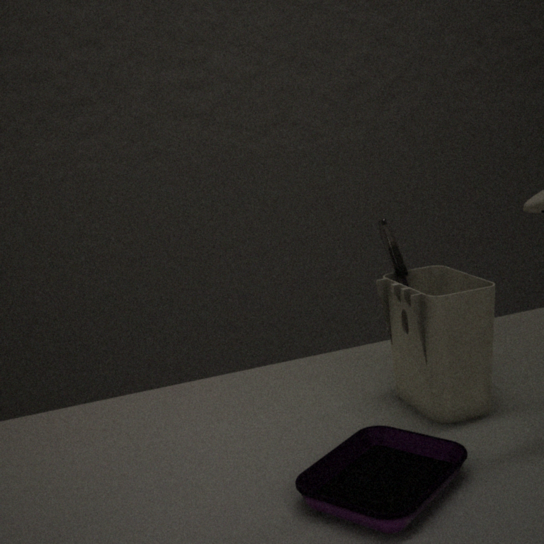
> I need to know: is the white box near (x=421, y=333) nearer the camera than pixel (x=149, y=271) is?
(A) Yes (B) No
(A) Yes
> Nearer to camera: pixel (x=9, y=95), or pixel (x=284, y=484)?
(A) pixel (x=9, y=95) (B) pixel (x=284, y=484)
(B) pixel (x=284, y=484)
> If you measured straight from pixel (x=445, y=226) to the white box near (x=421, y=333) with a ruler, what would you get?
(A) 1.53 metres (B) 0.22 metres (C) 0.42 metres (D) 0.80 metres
(D) 0.80 metres
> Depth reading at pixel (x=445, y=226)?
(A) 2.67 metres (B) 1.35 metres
(B) 1.35 metres
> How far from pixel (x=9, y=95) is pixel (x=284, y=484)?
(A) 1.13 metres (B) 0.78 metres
(B) 0.78 metres
